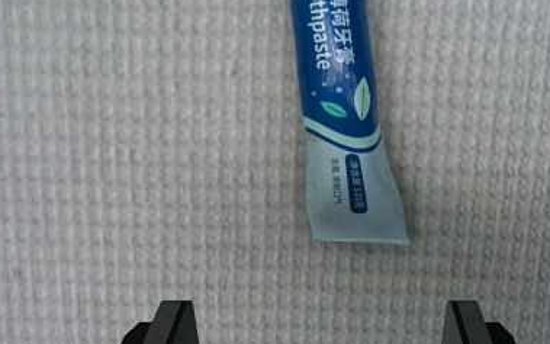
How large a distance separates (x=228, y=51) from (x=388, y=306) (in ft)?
0.53

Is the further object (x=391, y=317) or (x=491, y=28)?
(x=391, y=317)

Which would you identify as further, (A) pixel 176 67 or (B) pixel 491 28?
(A) pixel 176 67

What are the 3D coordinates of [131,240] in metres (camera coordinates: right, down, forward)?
(-0.078, 0.038, 0.318)

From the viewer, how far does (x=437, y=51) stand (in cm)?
28.2

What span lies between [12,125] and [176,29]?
101 millimetres

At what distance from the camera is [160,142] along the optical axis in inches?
12.12

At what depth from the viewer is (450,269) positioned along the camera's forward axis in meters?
0.30

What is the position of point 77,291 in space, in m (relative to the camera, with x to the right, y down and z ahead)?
(-0.109, 0.067, 0.326)

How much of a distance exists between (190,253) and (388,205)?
0.11 meters

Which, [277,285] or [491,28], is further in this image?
[277,285]

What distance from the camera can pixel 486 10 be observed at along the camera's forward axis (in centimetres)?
27.6

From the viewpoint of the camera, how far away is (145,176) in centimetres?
31.2

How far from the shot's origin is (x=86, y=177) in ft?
1.03

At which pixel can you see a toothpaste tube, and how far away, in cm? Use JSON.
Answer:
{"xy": [330, 45], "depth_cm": 25.5}

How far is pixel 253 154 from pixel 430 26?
11.2 centimetres

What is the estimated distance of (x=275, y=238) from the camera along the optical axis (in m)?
0.31

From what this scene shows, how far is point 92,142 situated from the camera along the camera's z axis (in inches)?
12.28
